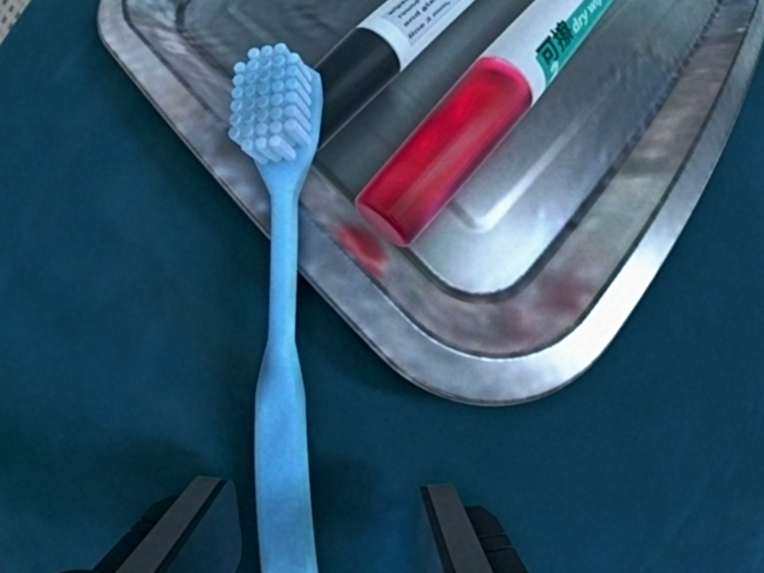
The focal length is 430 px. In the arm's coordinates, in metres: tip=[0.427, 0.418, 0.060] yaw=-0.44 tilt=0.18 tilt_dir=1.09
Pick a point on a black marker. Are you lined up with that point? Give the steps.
Black marker: at (406, 27)
Where the gripper would land: (330, 496)
Error right in the image ≈ 0.019 m
Error up in the image ≈ 0.117 m
Image right, in the arm's axes = (cos(yaw), sin(yaw)) = (cos(-0.44), sin(-0.44)) = (0.905, -0.426)
Image up, in the arm's axes = (-sin(yaw), cos(yaw)) = (0.426, 0.905)
Move = error right * image right + error up * image up = 0.019 * (0.905, -0.426) + 0.117 * (0.426, 0.905) = (0.067, 0.098) m
Goal = tip + move = (0.427, 0.418) + (0.067, 0.098) = (0.494, 0.516) m
Length of the move = sqrt(0.067^2 + 0.098^2) = 0.119 m
Lined up (within 0.02 m)? 0.119 >= 0.02, so no
